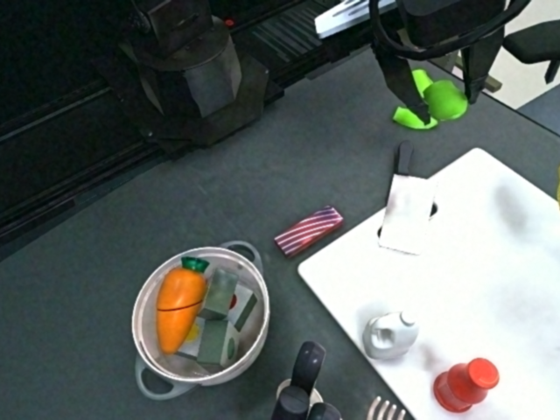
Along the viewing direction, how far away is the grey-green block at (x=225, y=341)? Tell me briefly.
It's roughly 32.5 cm from the lens.

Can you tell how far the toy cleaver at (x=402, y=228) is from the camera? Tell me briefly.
Maybe 41.2 cm.

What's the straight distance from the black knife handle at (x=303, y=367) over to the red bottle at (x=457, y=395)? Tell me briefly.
Straight line: 15.1 cm.

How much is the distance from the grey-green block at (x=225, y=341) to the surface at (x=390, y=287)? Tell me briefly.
Estimated: 16.8 cm.

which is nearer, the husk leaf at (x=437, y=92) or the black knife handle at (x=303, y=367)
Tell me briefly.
The black knife handle is closer to the camera.

